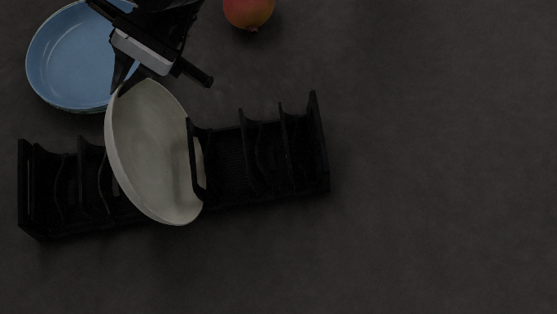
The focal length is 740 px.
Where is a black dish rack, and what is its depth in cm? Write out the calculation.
Location: (296, 140)
Endpoints: (189, 163), (324, 140)
Size in pixels = sqrt((324 - 189)**2 + (163 - 140)**2) = 137 px
True size ~ 17.7 cm
Depth = focal length * true size / size in pixels = 740 * 17.7 / 137 = 95.6 cm
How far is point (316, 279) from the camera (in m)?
0.957
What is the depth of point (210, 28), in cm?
112.9
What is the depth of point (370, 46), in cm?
110.8
